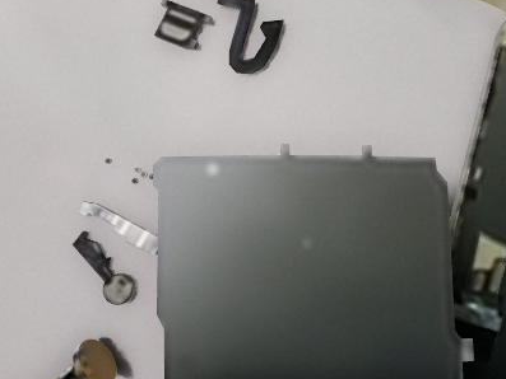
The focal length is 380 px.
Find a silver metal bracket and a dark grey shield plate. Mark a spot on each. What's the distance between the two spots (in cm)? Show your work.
Silver metal bracket: pixel (137, 234), depth ≈ 13.0 cm
Dark grey shield plate: pixel (261, 377), depth ≈ 8.6 cm
Offset in the image plane ≈ 5.1 cm
Depth offset = 13.0 - 8.6 = 4.4 cm
Distance = √(offset in the image plane² + depth offset²) = √(5.1² + 4.4²) = 6.7 cm
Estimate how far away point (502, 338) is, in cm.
12.5
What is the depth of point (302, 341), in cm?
8.6
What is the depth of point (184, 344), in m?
0.086
